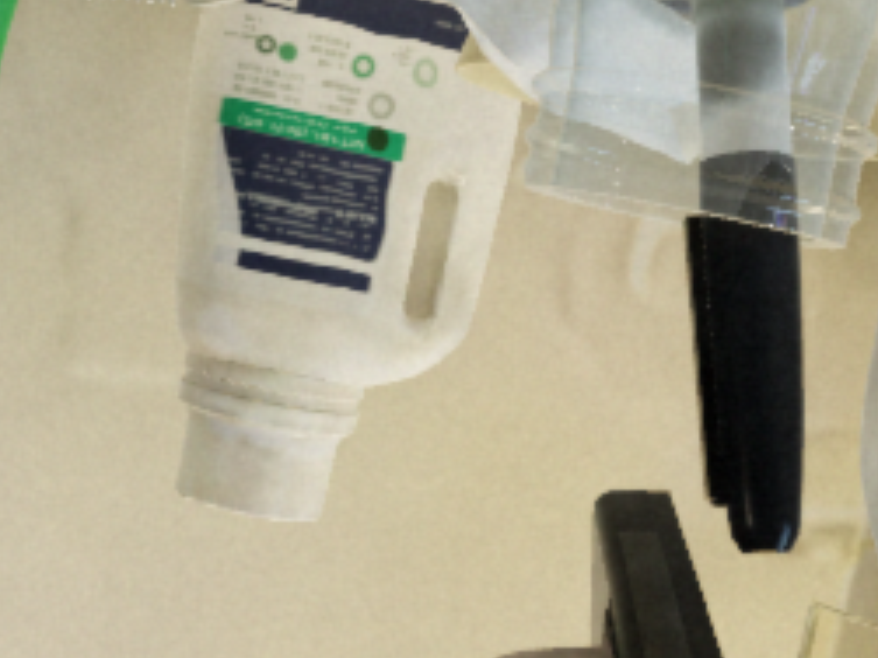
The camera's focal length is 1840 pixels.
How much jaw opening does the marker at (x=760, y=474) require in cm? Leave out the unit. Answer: 1.3
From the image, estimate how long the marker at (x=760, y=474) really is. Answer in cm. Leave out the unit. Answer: 4.0
